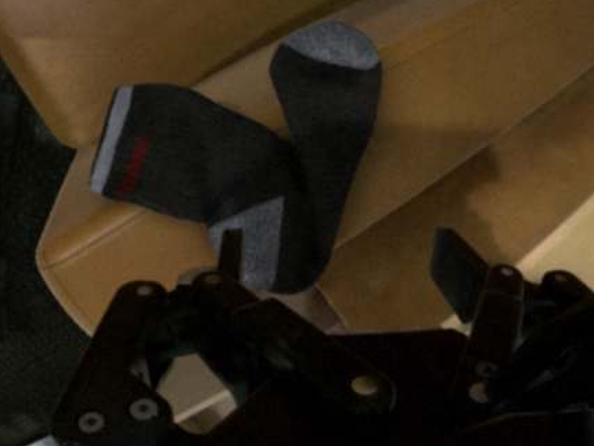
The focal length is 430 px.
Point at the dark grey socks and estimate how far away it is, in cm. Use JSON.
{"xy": [302, 197], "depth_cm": 24.3}
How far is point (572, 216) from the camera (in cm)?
29.0
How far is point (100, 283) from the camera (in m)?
0.24
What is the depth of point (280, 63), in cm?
21.9
